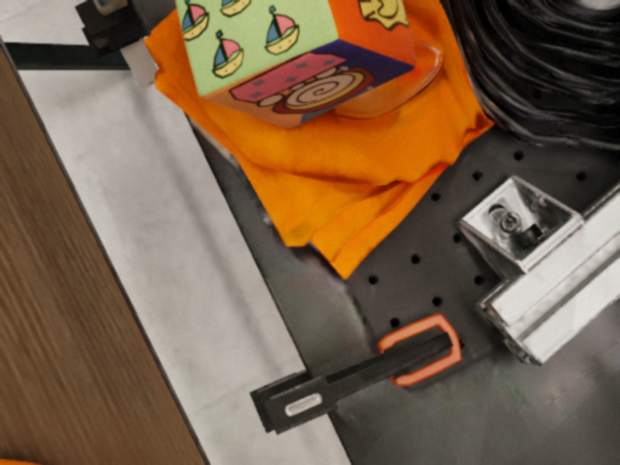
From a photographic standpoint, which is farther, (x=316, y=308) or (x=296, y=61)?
(x=316, y=308)

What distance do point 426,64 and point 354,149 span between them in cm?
5.7

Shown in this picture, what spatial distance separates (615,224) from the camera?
1.374 feet

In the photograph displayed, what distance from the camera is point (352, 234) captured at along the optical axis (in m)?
0.444

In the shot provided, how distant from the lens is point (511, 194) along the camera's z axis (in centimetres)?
45.3

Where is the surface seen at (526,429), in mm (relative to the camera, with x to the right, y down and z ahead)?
(116, 105, 456)

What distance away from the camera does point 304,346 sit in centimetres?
45.8

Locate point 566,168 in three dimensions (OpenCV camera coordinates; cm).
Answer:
(13.9, -3.4, 46.3)

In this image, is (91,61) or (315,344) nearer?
(315,344)

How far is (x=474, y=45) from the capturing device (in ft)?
1.436

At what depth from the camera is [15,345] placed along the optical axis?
45.9cm

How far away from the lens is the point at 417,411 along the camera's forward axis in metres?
0.456

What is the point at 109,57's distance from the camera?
1.132m

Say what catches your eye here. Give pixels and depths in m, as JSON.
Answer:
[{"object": "coiled black cable", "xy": [464, 23], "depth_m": 0.439}, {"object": "bar clamp", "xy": [429, 352], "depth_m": 0.429}]

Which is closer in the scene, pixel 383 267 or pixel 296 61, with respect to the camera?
pixel 296 61

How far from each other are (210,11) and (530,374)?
0.830ft

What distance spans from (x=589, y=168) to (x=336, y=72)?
16.6 centimetres

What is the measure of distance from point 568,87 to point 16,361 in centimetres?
32.3
